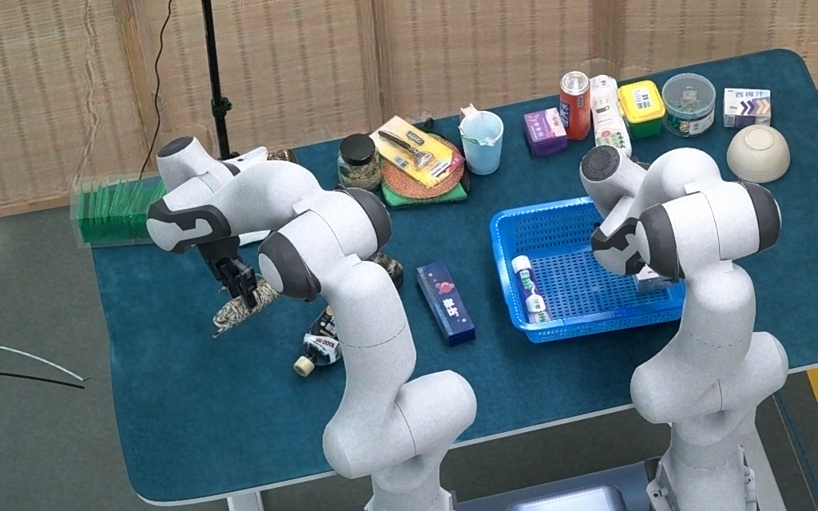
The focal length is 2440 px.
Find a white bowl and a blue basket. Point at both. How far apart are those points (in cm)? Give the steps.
White bowl: pixel (759, 151), depth: about 451.8 cm
Blue basket: pixel (512, 290), depth: about 430.0 cm
Difference in the image plane: about 53.0 cm
Depth difference = 451.8 - 430.0 = 21.8 cm
Distance = sqrt(difference in the image plane^2 + depth difference^2) = sqrt(53.0^2 + 21.8^2) = 57.3 cm
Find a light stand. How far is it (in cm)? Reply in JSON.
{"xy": [217, 108], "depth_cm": 490.9}
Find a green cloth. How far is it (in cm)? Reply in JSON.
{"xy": [401, 203], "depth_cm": 453.3}
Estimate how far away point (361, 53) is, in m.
5.33
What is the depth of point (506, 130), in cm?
465.0
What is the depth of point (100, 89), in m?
5.27
